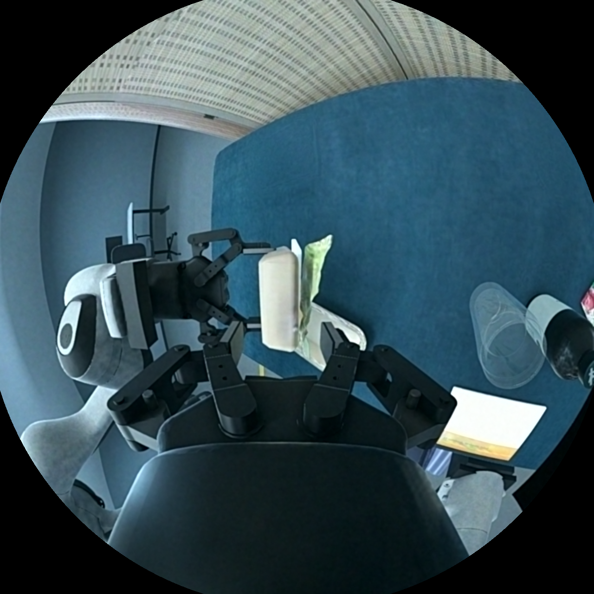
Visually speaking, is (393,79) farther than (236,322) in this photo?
Yes

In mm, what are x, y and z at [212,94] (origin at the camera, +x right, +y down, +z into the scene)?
(-222, -530, 352)

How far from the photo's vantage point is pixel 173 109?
37.0 centimetres

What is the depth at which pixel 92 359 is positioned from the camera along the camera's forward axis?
159mm

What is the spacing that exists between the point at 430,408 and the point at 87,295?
0.34 metres

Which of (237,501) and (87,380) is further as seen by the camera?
(87,380)

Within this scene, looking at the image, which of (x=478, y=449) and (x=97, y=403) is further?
(x=478, y=449)

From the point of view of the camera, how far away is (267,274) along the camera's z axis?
0.576 ft

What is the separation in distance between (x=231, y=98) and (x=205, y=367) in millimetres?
658

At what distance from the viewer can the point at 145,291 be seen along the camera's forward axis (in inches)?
7.22

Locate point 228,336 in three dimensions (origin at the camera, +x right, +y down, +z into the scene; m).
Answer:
(-0.041, 0.024, 0.123)

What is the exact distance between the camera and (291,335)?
0.19m

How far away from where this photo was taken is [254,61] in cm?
27.8

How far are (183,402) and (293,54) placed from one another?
660 mm

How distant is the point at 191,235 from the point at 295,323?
0.16 meters

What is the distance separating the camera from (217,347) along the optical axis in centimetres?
10.6

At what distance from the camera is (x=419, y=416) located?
65 millimetres
